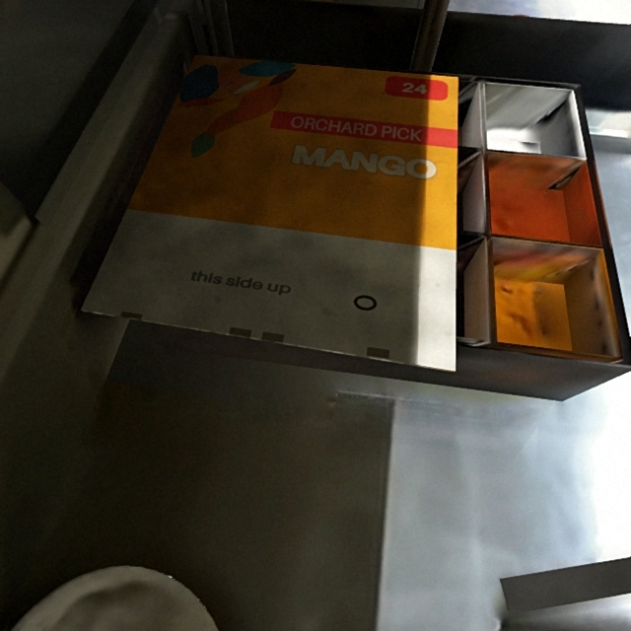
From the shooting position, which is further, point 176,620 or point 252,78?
point 252,78

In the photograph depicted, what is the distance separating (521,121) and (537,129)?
2.5cm

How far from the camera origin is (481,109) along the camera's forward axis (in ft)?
1.43

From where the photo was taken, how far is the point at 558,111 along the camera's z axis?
46.1 cm

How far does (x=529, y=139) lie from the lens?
49.8 cm

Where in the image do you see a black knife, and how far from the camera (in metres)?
(546,590), 0.329 metres

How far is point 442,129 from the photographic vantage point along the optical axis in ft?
1.34

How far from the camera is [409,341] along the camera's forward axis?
12.24 inches

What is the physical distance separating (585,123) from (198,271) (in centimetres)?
41.0

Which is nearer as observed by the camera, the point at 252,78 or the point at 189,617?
the point at 189,617

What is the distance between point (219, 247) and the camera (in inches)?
13.76

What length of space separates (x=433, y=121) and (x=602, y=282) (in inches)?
8.66

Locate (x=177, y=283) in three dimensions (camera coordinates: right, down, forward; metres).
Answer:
(-0.112, -0.026, 0.334)

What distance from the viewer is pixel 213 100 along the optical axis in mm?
429

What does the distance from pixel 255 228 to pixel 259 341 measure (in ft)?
0.33

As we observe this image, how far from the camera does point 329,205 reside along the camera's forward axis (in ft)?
1.21

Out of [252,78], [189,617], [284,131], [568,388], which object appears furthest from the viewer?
[252,78]

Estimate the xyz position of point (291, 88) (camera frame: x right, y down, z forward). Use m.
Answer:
(-0.026, -0.243, 0.437)
